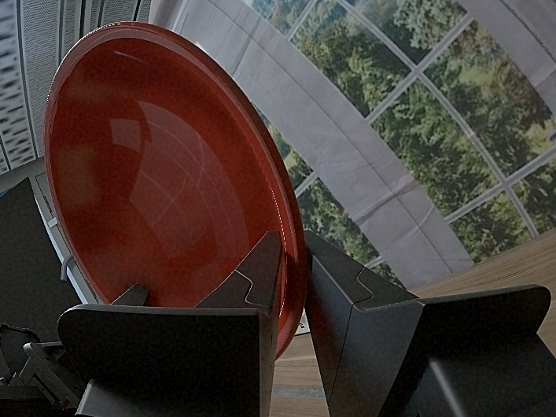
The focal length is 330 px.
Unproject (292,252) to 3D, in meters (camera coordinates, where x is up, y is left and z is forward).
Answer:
(-0.012, -0.004, 0.090)

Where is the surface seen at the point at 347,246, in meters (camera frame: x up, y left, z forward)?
(-0.074, -0.137, 0.641)

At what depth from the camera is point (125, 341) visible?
37mm

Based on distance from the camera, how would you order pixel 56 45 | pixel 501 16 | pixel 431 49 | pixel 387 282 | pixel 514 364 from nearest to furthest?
1. pixel 514 364
2. pixel 387 282
3. pixel 501 16
4. pixel 431 49
5. pixel 56 45

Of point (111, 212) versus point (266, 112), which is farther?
point (266, 112)

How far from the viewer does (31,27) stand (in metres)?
0.982

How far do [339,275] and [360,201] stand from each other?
51.9 cm

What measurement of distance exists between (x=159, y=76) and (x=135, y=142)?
5.4cm

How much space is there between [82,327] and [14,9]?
1537mm

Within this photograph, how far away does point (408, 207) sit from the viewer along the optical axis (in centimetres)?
51.7

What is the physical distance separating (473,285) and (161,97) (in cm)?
45.7

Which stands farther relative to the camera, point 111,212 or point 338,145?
point 338,145

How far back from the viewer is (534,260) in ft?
1.088

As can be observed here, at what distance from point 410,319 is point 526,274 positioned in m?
0.409

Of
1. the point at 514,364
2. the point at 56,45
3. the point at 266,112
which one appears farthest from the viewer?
the point at 56,45

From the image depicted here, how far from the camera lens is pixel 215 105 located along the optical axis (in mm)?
120

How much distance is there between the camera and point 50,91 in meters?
0.127

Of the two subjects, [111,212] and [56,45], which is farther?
[56,45]

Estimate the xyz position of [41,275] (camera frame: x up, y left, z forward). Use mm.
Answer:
(-368, 1317, 1482)

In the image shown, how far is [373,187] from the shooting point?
0.547 metres

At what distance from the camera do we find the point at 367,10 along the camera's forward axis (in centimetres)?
41.8

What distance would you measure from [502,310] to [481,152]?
1.482 feet

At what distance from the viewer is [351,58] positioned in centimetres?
47.2
